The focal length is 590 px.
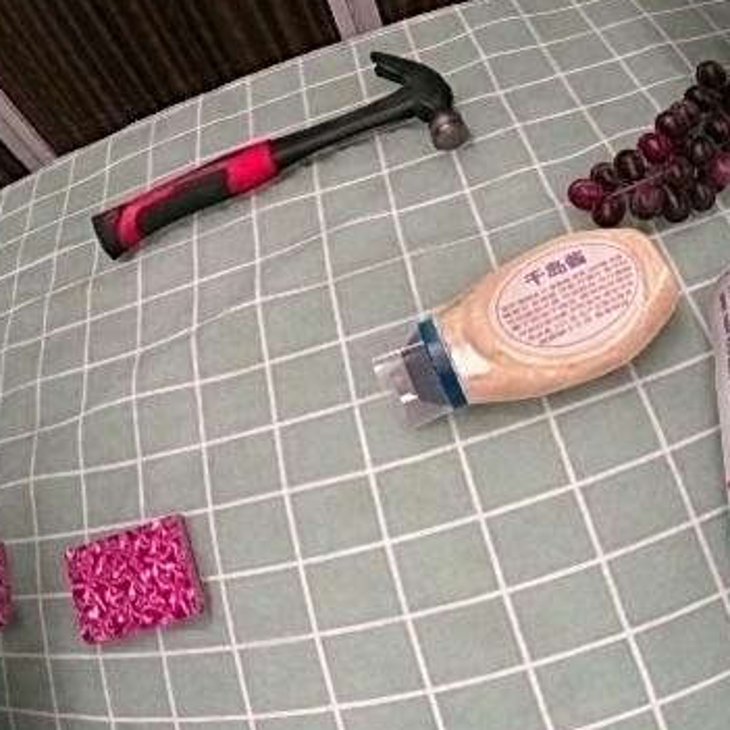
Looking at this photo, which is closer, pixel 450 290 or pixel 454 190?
pixel 450 290

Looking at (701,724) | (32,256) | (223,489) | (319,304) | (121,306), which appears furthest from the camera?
(32,256)

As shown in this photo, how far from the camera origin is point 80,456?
36.5 cm

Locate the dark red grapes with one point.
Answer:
(681,140)

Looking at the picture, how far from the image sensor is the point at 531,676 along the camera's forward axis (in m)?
0.245

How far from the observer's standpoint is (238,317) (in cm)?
36.7

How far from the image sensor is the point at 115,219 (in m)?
0.407

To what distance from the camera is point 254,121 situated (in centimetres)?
44.1

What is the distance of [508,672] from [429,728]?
0.156ft

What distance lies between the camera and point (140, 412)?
0.363 metres

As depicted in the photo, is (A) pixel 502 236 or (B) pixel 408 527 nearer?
(B) pixel 408 527

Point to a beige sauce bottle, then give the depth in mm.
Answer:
(604, 304), 255 mm

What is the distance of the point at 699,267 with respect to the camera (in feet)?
0.949

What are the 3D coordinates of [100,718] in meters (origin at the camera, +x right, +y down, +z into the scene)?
(-0.163, 0.216, 0.295)

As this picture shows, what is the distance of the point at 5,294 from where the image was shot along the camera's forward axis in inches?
18.00

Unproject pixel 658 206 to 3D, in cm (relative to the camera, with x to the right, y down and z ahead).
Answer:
(16.0, -8.3, 28.7)

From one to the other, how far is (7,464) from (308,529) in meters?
0.244

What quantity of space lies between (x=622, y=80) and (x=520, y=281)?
207 millimetres

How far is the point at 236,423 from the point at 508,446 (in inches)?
6.08
